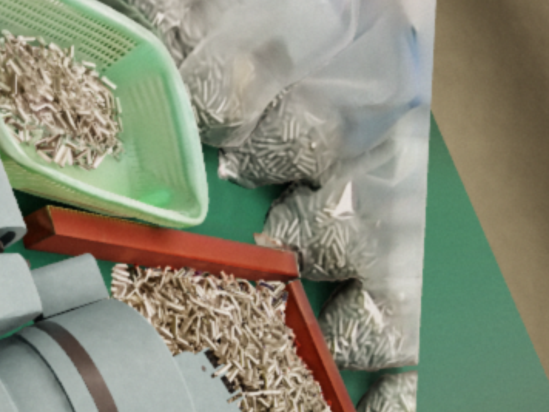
<question>How far into the scene is the red brown bar near [262, 264], counting from the camera? (Unit: centimeters)</question>
<answer>139 centimetres</answer>
<question>The green perforated basket near [158, 136] is how far from the camera? (Unit: centimeters)</question>
<answer>130 centimetres</answer>
<question>Checking: how far is the spot at pixel [235, 310] from my camera right now? (Unit: centimeters)</question>
<answer>131 centimetres</answer>
<question>Find the distance between the spot at pixel [372, 42] and the camera. (Unit: centimeters)</question>
<answer>145 centimetres</answer>
<question>What's the camera's distance to the spot at pixel [329, 147]? (Unit: centimeters)</question>
<answer>148 centimetres</answer>
<question>Which one's nearer, the spot at pixel [363, 247] or the spot at pixel [440, 175]?</question>
<answer>the spot at pixel [363, 247]</answer>
